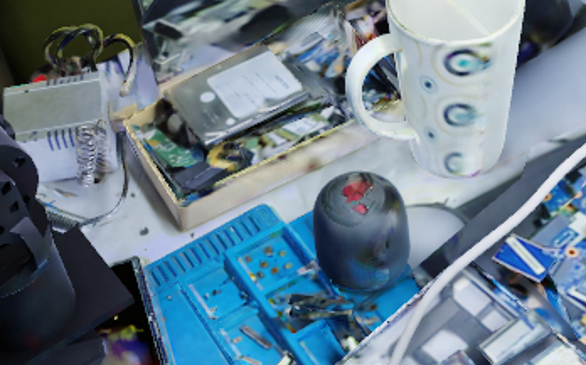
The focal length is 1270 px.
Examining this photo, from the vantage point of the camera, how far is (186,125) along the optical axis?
0.927 meters

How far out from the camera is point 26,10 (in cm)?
166.4

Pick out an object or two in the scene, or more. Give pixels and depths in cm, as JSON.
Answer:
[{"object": "white patterned mug", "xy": [460, 61], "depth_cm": 80.3}, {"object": "parts box", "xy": [339, 145], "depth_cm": 92.8}]

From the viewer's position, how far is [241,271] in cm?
87.1

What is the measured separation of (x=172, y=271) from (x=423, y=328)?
7.53 inches

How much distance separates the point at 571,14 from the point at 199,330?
39.3cm

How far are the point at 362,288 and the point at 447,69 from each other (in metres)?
0.157

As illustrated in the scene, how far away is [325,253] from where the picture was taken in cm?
83.7

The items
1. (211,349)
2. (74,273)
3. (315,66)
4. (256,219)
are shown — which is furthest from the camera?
(315,66)

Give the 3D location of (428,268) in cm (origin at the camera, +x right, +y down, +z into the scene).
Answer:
(9.1, 5.8, 85.8)

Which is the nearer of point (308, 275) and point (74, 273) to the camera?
point (74, 273)

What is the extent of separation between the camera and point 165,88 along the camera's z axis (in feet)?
3.188

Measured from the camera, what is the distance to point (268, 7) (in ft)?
3.194

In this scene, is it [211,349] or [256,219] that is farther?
[256,219]

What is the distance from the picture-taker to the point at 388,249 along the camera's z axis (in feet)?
2.709

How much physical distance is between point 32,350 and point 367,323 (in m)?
0.251

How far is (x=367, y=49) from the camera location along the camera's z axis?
0.820 meters

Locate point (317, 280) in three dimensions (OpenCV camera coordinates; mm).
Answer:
(17, 67, 868)
